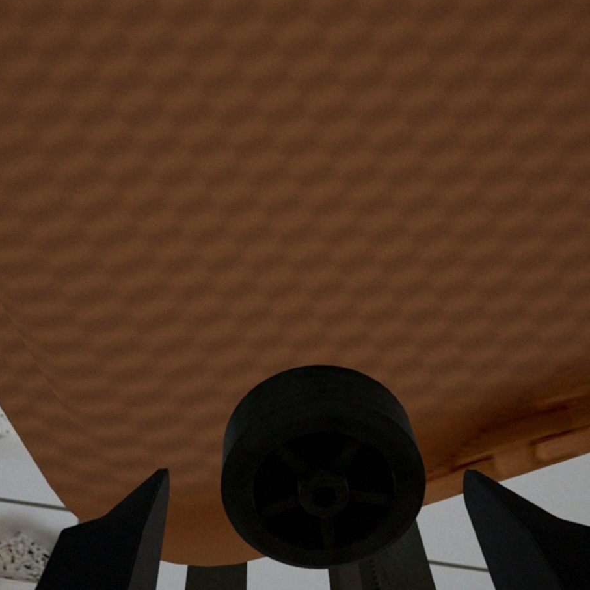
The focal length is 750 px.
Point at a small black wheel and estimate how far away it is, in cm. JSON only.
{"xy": [304, 492], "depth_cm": 14.6}
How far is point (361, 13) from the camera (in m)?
0.131
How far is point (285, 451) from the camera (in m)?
0.145
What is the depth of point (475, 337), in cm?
15.4
